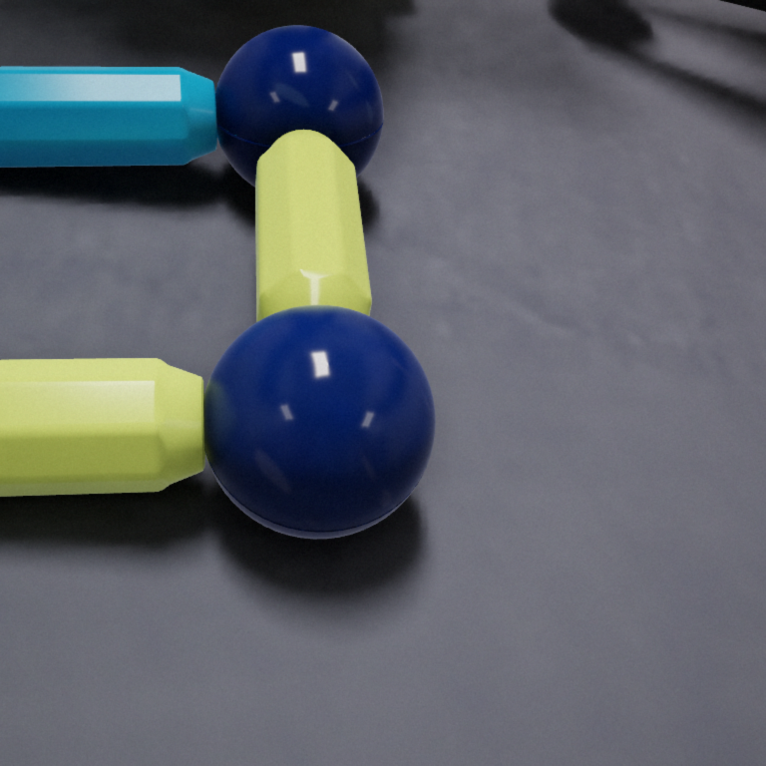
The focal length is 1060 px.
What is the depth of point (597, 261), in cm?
23.4
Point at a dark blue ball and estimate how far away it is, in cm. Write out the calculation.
Location: (302, 425)
Edge pixels: (319, 305), (319, 538)
Size in the image = 538 - 305 = 233 px
Actual size ~ 3.3 cm
Distance from the camera = focal length * actual size / size in the image = 1060 * 3.3 / 233 = 15.0 cm
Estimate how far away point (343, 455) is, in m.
0.141
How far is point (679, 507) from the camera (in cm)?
18.6
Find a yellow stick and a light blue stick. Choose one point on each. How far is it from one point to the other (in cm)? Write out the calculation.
Yellow stick: pixel (95, 407), depth ~ 14.4 cm
Light blue stick: pixel (58, 118), depth ~ 19.9 cm
Offset across the image ~ 5.7 cm
Depth offset = 19.9 - 14.4 = 5.5 cm
Straight-line distance = sqrt(offset across the image**2 + depth offset**2) = sqrt(5.7**2 + 5.5**2) = 7.9 cm
